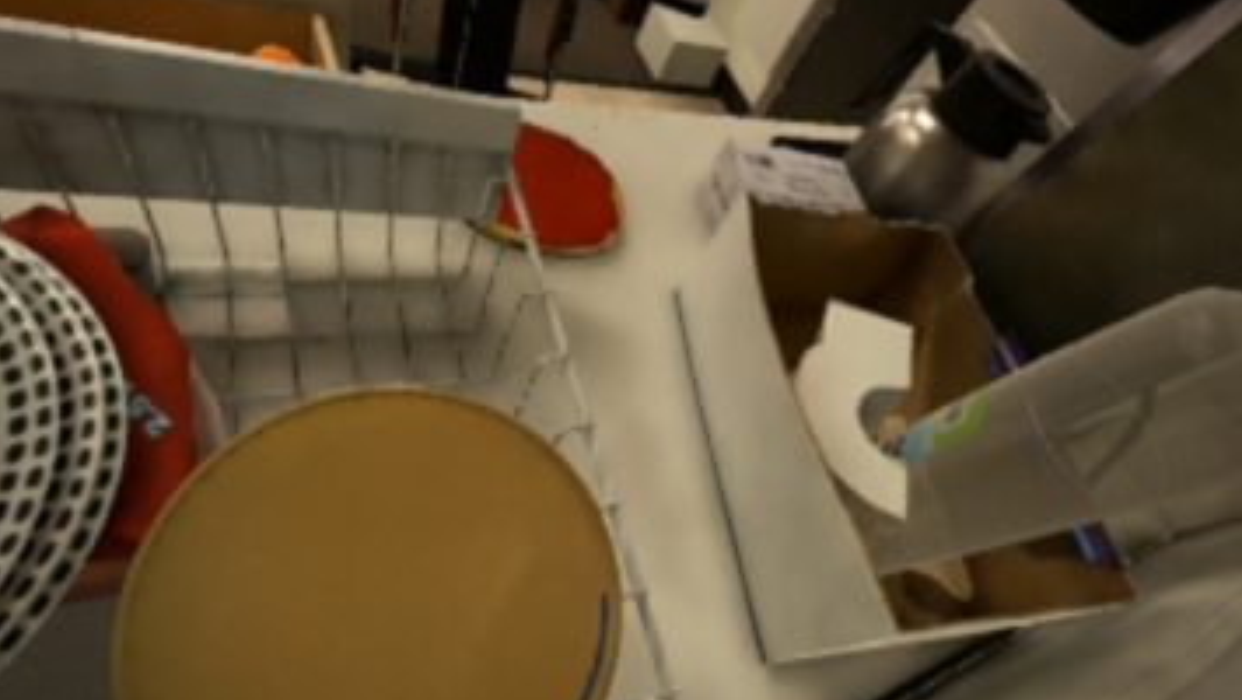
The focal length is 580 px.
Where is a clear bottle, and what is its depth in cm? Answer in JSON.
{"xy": [1229, 355], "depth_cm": 23.2}
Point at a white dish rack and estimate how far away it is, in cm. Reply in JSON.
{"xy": [12, 82], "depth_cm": 27.3}
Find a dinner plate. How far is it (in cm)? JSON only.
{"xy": [78, 432], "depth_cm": 23.4}
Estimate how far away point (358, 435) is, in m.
0.197
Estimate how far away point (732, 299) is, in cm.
41.7
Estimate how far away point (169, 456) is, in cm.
25.4
